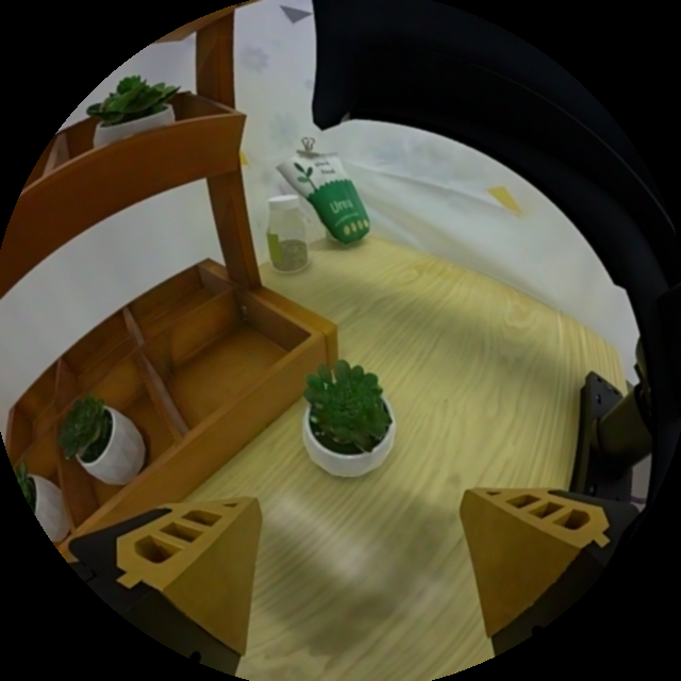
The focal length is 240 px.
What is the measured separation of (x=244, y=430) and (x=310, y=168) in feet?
1.144

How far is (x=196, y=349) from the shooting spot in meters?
0.230

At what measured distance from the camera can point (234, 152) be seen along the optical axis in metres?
0.125

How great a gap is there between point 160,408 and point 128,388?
94mm

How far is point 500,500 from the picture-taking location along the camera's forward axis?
5.6 centimetres

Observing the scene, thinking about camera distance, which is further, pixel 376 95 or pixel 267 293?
pixel 267 293

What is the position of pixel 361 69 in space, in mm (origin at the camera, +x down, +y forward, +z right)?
(-19, 9, 1)

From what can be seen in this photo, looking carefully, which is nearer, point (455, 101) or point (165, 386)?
point (455, 101)

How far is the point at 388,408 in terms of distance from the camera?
14.2cm

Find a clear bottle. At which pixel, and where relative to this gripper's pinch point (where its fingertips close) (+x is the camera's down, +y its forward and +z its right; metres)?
(283, 252), offset (-0.192, 0.256, -0.093)

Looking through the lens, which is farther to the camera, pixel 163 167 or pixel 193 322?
pixel 193 322

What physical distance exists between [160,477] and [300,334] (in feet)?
0.497

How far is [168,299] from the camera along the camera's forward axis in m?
0.283

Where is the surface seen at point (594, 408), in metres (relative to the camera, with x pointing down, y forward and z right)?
(0.068, 0.141, 0.256)

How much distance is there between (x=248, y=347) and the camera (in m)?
0.234

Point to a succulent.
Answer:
[361, 427]

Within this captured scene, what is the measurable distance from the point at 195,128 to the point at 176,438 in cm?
19.2

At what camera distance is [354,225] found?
1.267ft

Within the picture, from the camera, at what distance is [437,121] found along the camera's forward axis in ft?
0.034
